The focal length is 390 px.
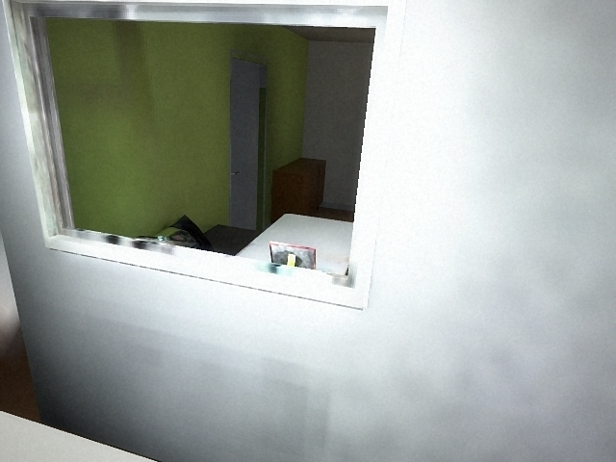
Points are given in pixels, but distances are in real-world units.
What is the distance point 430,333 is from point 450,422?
0.373 metres

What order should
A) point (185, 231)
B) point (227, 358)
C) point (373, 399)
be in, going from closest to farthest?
point (373, 399)
point (227, 358)
point (185, 231)

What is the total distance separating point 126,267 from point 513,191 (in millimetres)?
1457

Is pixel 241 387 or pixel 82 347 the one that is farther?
pixel 82 347

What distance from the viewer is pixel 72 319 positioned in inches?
70.76

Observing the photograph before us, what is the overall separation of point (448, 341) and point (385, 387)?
30.8cm

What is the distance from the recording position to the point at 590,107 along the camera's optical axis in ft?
3.360

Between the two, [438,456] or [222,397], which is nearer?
[438,456]

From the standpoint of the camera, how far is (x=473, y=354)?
1.326 meters

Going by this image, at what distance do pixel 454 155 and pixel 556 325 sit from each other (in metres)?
0.629

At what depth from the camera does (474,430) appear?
4.646ft

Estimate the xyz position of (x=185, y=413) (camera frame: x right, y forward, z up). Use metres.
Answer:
(-0.564, 1.791, -0.838)

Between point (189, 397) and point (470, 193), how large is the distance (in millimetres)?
1459

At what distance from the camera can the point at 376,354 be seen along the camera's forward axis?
1.426 m

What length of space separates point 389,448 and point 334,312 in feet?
2.029

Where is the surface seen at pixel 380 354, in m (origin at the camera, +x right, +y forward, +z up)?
(0.265, 1.422, -0.451)

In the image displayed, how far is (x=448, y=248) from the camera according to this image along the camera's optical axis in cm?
123.8

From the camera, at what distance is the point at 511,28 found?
3.337 feet

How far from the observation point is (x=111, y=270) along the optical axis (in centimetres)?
164.4

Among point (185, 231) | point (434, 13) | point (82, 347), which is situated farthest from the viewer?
point (185, 231)

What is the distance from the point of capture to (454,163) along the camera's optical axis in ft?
3.788

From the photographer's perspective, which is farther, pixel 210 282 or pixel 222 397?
pixel 222 397

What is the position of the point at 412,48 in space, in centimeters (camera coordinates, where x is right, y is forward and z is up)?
(29.3, 109.2, 51.1)
